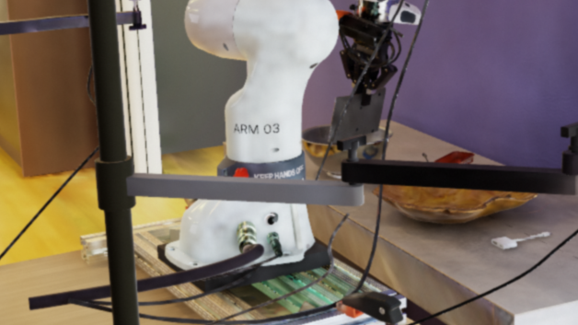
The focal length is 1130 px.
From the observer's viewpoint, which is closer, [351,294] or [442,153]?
[351,294]

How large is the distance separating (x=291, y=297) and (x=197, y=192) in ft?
1.440

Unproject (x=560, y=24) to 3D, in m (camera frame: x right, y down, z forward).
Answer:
(0.526, -0.267, 2.178)

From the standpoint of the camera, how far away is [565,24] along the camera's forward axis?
2165mm

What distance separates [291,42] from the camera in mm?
1532

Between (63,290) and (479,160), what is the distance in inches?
41.79

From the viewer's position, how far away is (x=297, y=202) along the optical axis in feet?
3.918

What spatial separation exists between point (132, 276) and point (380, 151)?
1.108 meters

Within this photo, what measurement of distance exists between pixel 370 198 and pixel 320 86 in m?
1.020

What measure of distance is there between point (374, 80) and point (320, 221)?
303mm

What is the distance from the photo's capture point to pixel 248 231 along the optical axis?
1590 millimetres

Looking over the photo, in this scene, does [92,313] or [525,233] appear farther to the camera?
[525,233]

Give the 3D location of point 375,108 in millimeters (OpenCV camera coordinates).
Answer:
(177, -111, 2317)

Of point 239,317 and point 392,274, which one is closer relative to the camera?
point 239,317

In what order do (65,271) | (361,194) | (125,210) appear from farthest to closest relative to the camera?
1. (65,271)
2. (125,210)
3. (361,194)

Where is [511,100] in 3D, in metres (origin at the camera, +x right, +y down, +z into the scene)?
(0.466, -0.129, 2.363)

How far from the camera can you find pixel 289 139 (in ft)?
5.346

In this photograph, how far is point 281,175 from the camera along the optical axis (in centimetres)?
162.8

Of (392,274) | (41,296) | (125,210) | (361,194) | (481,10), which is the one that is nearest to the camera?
(361,194)

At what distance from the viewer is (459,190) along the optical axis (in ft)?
7.014

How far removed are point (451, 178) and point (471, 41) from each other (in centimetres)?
137.4

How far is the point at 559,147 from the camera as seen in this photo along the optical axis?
224.1 centimetres

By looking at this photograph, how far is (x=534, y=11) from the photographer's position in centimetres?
224.7
